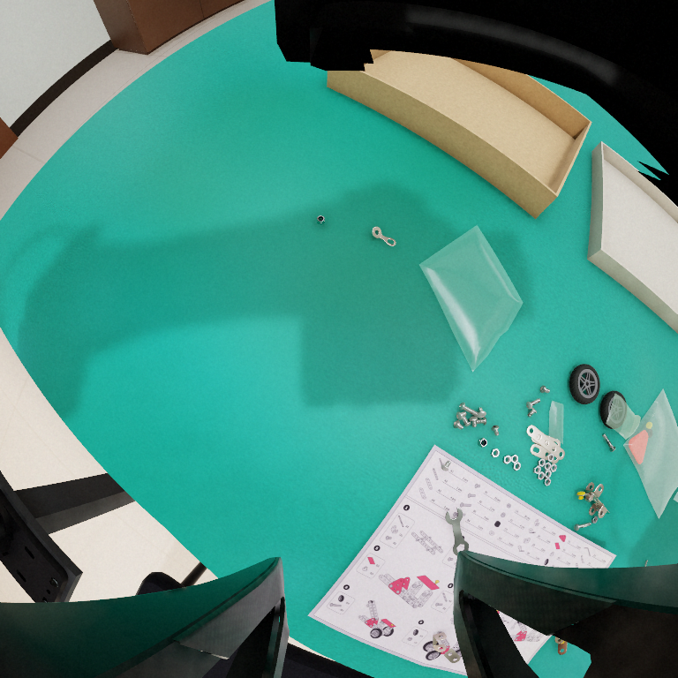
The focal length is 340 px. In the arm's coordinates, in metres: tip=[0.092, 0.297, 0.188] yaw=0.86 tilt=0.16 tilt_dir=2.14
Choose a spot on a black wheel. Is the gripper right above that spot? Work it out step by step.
Black wheel: at (576, 392)
Spot straight below the gripper: (339, 478)
Error right in the image ≈ 0.203 m
Error up in the image ≈ 0.056 m
Image right, in the arm's axes = (cos(yaw), sin(yaw)) = (cos(0.86), sin(0.86)) = (0.652, 0.758)
Image up, in the arm's axes = (-sin(yaw), cos(yaw)) = (-0.758, 0.652)
Move = error right × image right + error up × image up = 0.203 × (0.652, 0.758) + 0.056 × (-0.758, 0.652) = (0.090, 0.190) m
Goal = tip + move = (0.092, 0.297) + (0.090, 0.190) = (0.182, 0.487) m
Length of the move = √(0.090² + 0.190²) = 0.210 m
Lined up (within 0.02 m)? 0.210 ≥ 0.02, so no
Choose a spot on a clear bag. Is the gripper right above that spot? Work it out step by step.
Clear bag: at (623, 420)
Spot straight below the gripper: (339, 478)
Error right in the image ≈ 0.264 m
Error up in the image ≈ 0.024 m
Image right, in the arm's axes = (cos(yaw), sin(yaw)) = (cos(0.86), sin(0.86)) = (0.652, 0.758)
Image up, in the arm's axes = (-sin(yaw), cos(yaw)) = (-0.758, 0.652)
Move = error right × image right + error up × image up = 0.264 × (0.652, 0.758) + 0.024 × (-0.758, 0.652) = (0.154, 0.216) m
Goal = tip + move = (0.092, 0.297) + (0.154, 0.216) = (0.246, 0.513) m
Length of the move = √(0.154² + 0.216²) = 0.265 m
Lined up (within 0.02 m)? 0.265 ≥ 0.02, so no
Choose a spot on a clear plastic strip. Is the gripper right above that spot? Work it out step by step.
Clear plastic strip: at (553, 423)
Spot straight below the gripper: (339, 478)
Error right in the image ≈ 0.180 m
Error up in the image ≈ 0.031 m
Image right, in the arm's axes = (cos(yaw), sin(yaw)) = (cos(0.86), sin(0.86)) = (0.652, 0.758)
Image up, in the arm's axes = (-sin(yaw), cos(yaw)) = (-0.758, 0.652)
Move = error right × image right + error up × image up = 0.180 × (0.652, 0.758) + 0.031 × (-0.758, 0.652) = (0.094, 0.157) m
Goal = tip + move = (0.092, 0.297) + (0.094, 0.157) = (0.186, 0.454) m
Length of the move = √(0.094² + 0.157²) = 0.183 m
Lined up (within 0.02 m)? 0.183 ≥ 0.02, so no
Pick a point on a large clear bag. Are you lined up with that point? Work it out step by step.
Large clear bag: at (659, 485)
Spot straight below the gripper: (339, 478)
Error right in the image ≈ 0.343 m
Error up in the image ≈ -0.056 m
Image right, in the arm's axes = (cos(yaw), sin(yaw)) = (cos(0.86), sin(0.86)) = (0.652, 0.758)
Image up, in the arm's axes = (-sin(yaw), cos(yaw)) = (-0.758, 0.652)
Move = error right × image right + error up × image up = 0.343 × (0.652, 0.758) + (-0.056) × (-0.758, 0.652) = (0.266, 0.223) m
Goal = tip + move = (0.092, 0.297) + (0.266, 0.223) = (0.358, 0.520) m
Length of the move = √(0.266² + 0.223²) = 0.347 m
Lined up (within 0.02 m)? 0.347 ≥ 0.02, so no
